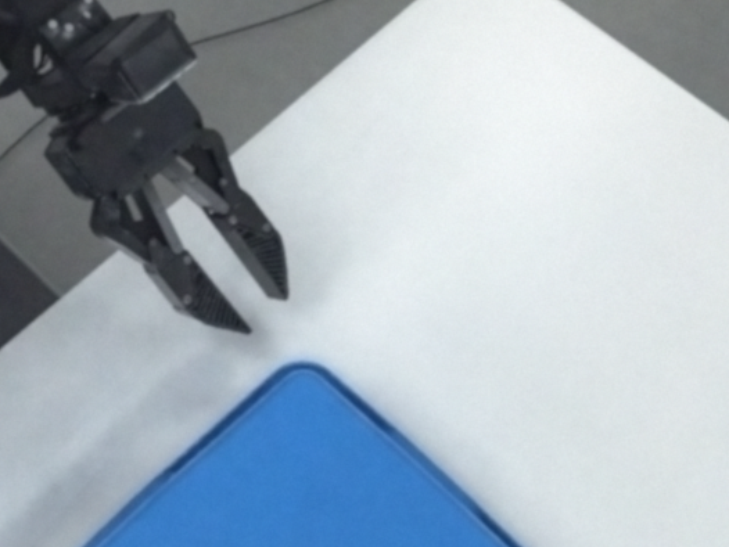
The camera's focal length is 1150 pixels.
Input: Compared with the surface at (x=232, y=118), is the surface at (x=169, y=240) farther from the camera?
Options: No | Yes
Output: No
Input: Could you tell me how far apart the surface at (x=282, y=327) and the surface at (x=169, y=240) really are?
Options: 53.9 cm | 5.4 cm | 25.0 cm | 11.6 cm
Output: 11.6 cm
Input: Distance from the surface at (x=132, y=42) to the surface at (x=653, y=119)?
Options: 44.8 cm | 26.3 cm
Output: 44.8 cm
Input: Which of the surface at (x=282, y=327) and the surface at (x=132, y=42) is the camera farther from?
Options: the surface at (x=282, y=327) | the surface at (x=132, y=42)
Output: the surface at (x=282, y=327)
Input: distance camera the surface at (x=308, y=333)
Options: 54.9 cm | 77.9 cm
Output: 77.9 cm
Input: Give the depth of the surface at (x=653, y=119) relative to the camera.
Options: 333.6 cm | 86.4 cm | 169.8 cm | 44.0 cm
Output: 86.4 cm
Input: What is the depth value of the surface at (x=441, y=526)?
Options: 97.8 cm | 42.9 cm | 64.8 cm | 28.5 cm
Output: 64.8 cm
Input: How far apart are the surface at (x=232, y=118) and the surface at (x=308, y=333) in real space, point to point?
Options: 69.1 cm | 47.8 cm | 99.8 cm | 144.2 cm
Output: 99.8 cm
